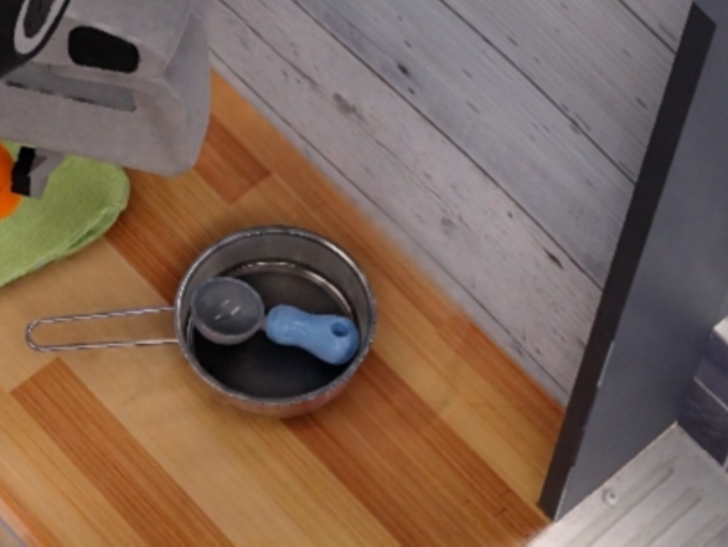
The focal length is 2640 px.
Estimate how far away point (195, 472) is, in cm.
126.1
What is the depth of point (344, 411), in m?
1.282
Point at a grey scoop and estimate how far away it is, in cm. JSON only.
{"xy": [213, 299], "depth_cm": 130.1}
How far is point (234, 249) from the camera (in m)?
1.304
